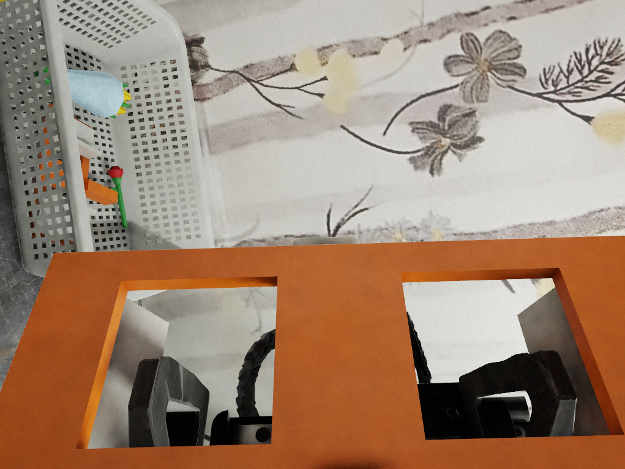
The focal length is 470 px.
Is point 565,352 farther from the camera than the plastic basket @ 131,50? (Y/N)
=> N
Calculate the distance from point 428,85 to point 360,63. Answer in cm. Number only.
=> 9.9
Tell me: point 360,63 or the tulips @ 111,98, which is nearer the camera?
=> tulips @ 111,98
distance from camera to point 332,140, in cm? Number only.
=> 67.4
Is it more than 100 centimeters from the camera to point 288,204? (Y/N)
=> N
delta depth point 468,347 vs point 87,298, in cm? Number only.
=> 54.4
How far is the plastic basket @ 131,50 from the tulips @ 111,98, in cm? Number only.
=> 12.2
